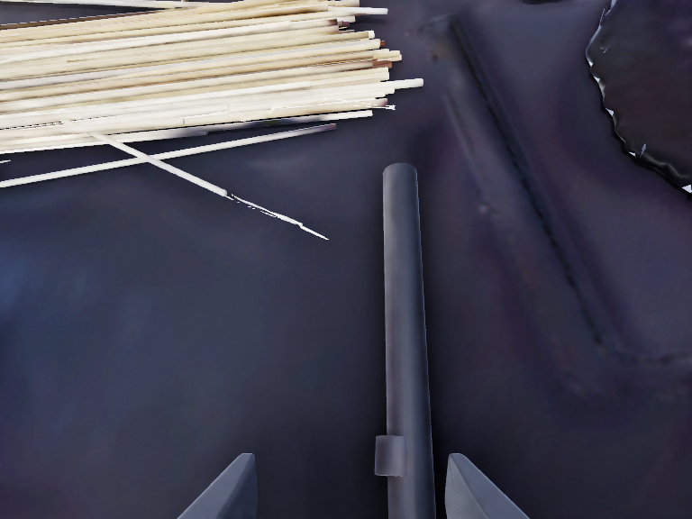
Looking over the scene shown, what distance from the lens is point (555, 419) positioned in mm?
135

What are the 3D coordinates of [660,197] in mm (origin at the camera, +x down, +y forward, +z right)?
(-23, 167, 115)

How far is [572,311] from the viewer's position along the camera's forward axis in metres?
0.149

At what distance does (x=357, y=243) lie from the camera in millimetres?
162

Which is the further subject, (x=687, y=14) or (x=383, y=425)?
(x=687, y=14)

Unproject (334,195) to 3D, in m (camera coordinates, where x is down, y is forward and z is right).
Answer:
(-0.024, 0.171, -0.004)

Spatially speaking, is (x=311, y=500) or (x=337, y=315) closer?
(x=311, y=500)

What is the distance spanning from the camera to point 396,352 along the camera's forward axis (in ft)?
0.435

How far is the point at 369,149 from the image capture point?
180mm

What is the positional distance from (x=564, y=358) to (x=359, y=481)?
73 mm

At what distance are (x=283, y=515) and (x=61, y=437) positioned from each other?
0.231 feet

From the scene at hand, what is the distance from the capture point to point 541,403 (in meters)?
0.137

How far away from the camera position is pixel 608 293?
0.496ft

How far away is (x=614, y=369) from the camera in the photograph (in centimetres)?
14.0

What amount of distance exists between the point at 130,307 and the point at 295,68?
0.113 meters

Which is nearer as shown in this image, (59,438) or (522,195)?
(59,438)

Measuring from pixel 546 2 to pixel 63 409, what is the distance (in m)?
0.258
